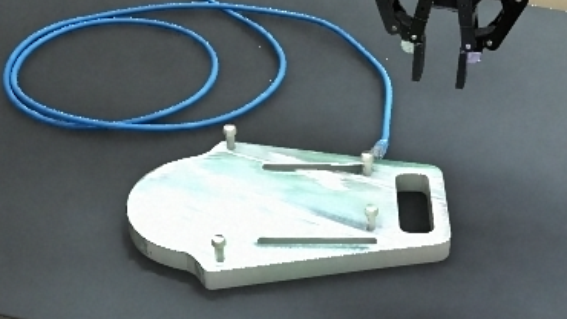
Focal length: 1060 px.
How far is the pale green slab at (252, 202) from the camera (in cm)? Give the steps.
Physical size: about 28.2 cm
Endpoints: (127, 218), (442, 179)
Apparent size = sqrt((442 - 127)^2 + (218 - 179)^2) = 317 px
Distance from the camera = focal length * physical size / apparent size = 1060 * 28.2 / 317 = 94.3 cm
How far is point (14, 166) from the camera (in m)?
0.994
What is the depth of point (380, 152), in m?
1.008
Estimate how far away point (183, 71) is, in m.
1.137
